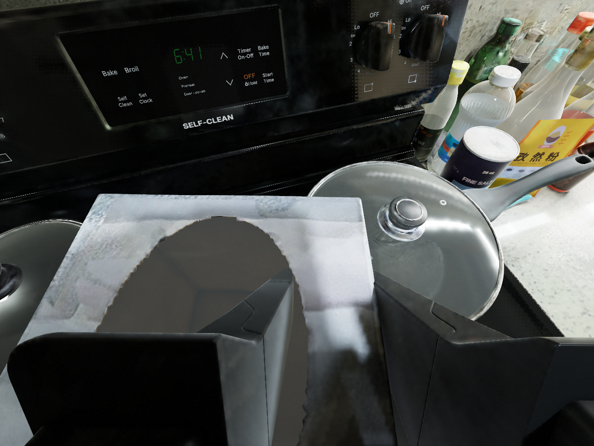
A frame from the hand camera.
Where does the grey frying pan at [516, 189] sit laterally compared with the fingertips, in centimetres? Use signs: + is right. +30.7
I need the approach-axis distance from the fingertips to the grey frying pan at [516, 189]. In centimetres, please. 29.2
